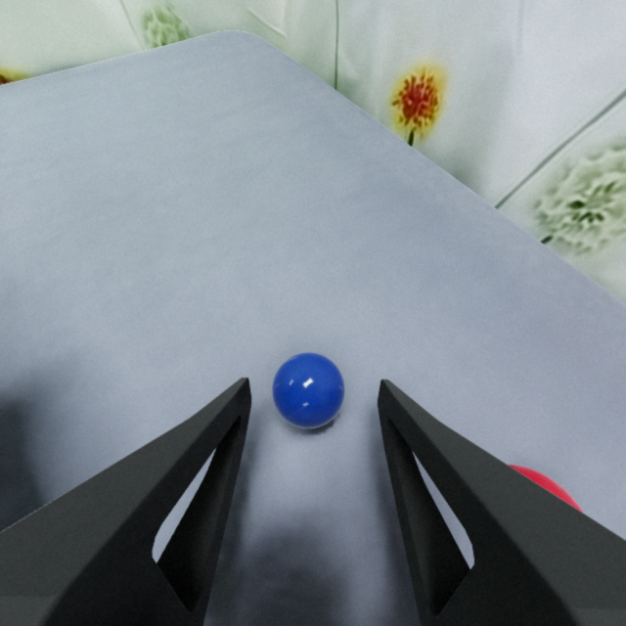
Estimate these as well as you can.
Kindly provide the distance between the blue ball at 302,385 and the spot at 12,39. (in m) Approximately 0.464 m.
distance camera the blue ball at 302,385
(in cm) Approximately 10.4 cm.
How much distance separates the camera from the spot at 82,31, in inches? Approximately 11.1 in.
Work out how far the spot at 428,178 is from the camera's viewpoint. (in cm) Approximately 20.6 cm.
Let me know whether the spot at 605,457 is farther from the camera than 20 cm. No.
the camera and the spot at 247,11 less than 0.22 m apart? No.
